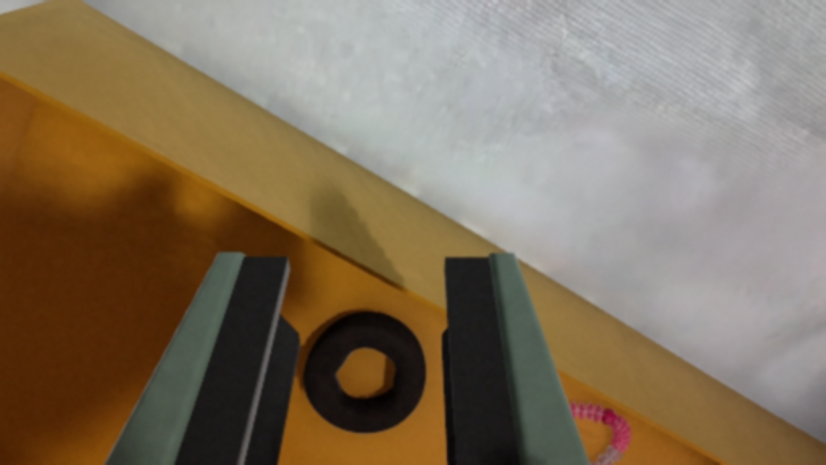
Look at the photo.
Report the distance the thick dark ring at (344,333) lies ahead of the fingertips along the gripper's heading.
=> Depth-wise, along the approach, the thick dark ring lies in front of the fingers by 7.2 cm.
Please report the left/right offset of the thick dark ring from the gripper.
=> The side-to-side move that centers the gripper on the thick dark ring is 1.5 cm left.
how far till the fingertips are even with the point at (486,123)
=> Ignoring sideways offset, the point at (486,123) is ahead of the fingertips along the gripper's pointing direction by 9.7 cm.
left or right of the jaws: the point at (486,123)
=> To reach the point at (486,123), the hand has to go right.
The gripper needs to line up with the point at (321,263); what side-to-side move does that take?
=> The off-center distance of the point at (321,263) from the gripper centerline is 2.3 cm left.
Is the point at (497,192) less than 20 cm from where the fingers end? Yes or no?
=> Yes.
